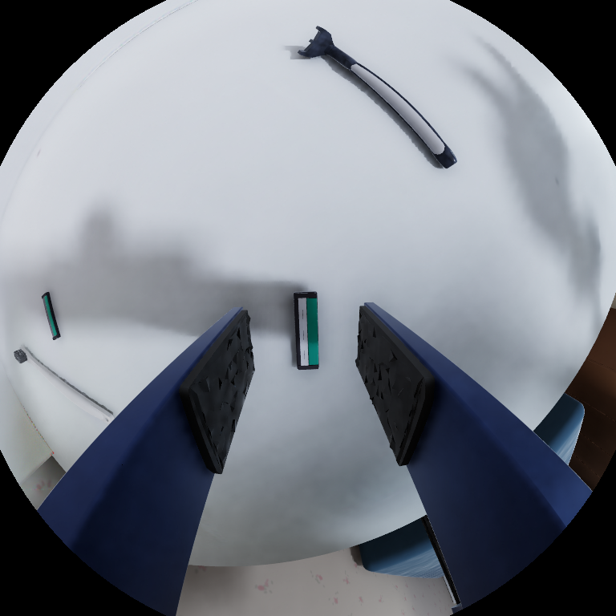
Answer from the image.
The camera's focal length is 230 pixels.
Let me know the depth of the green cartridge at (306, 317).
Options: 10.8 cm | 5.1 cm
10.8 cm
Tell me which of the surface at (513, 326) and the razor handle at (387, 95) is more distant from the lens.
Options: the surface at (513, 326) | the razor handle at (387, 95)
the surface at (513, 326)
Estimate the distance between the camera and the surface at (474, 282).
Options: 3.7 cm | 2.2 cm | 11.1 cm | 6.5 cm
11.1 cm
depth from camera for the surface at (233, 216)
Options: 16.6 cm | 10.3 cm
10.3 cm
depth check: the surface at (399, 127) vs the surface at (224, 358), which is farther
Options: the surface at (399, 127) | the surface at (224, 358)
the surface at (399, 127)
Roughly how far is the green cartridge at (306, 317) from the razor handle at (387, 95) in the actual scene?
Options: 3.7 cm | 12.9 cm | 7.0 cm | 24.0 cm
12.9 cm
